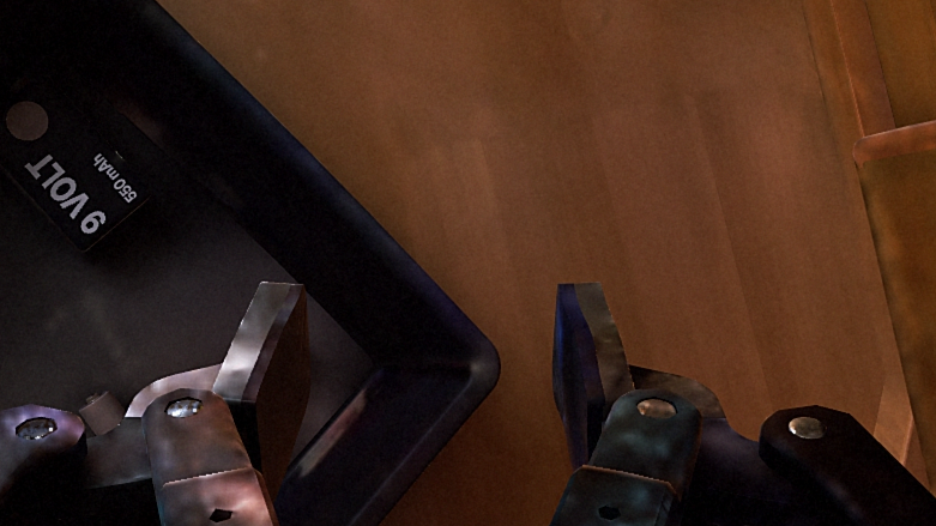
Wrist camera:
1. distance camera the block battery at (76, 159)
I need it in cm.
The camera is 33.6 cm from the block battery at (76, 159).
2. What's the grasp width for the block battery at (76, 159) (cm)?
Looks like 2.7 cm.
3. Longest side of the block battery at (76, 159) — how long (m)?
Approximately 0.045 m.
